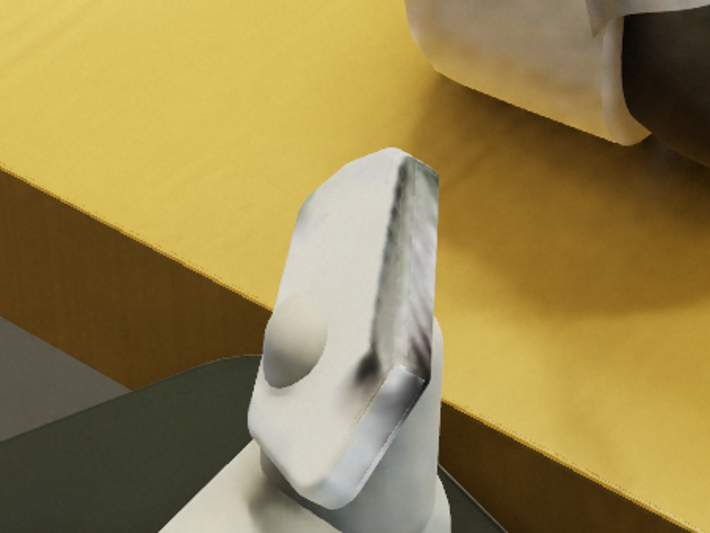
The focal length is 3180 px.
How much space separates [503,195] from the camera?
618 millimetres

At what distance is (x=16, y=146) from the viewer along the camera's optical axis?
63.7cm

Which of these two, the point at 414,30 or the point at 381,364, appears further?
the point at 414,30

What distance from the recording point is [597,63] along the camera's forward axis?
0.58 m

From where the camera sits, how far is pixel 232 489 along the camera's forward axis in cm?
49.4

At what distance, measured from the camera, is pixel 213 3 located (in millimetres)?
680

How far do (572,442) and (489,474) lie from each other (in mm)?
19

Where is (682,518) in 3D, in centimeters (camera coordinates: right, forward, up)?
(5.5, 53.8, -4.3)

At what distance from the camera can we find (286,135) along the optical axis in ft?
2.09

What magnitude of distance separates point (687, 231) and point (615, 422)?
0.06 meters

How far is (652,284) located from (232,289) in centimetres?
7.8

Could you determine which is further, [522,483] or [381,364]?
[522,483]

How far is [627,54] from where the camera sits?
1.917ft

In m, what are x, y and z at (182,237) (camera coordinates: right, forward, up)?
(-0.033, 0.609, 0.006)

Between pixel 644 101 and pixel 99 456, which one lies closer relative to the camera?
pixel 99 456

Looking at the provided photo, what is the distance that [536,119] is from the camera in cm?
63.9

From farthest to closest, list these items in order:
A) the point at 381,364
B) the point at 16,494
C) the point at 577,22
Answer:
1. the point at 577,22
2. the point at 16,494
3. the point at 381,364

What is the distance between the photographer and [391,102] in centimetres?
64.6

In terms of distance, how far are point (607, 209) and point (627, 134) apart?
0.01 meters

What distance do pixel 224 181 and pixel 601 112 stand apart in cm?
7.8

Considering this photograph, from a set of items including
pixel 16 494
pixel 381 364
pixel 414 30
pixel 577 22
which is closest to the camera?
pixel 381 364

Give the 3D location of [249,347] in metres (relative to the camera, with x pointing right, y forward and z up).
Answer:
(-0.020, 0.600, -0.015)

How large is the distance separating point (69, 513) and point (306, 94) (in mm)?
140
